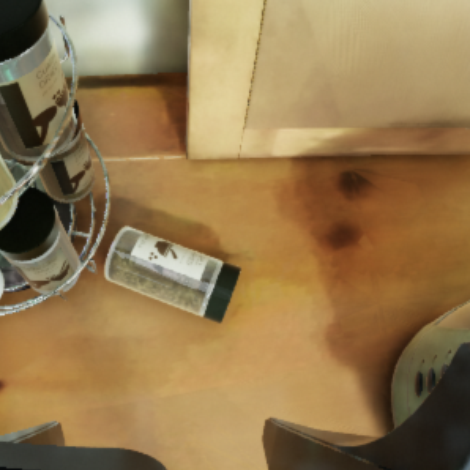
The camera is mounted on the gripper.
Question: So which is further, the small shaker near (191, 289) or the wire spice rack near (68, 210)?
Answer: the wire spice rack

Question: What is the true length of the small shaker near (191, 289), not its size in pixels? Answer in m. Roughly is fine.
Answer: 0.08 meters

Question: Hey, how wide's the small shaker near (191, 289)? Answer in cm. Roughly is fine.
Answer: 4 centimeters

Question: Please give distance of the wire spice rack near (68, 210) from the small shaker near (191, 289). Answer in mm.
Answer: 127 millimeters

